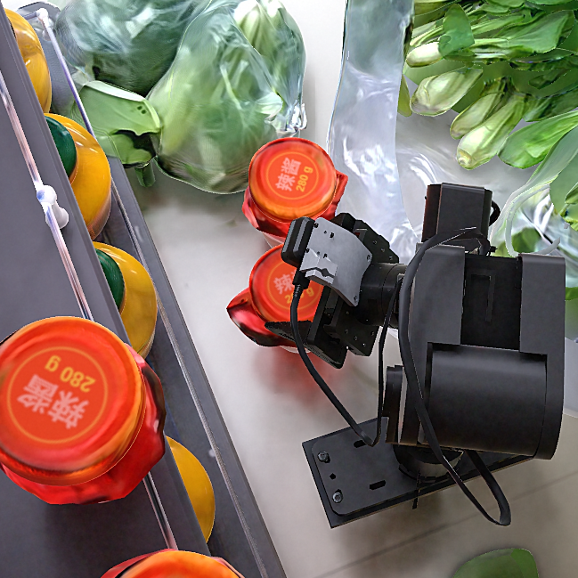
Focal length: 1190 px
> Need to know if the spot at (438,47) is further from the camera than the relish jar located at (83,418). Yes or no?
yes
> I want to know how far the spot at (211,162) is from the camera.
around 1.22 m
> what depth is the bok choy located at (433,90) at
around 1.26 m
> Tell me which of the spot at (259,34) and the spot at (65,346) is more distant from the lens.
the spot at (259,34)
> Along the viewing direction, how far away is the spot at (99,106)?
around 1.23 m
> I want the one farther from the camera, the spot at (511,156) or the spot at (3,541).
the spot at (511,156)
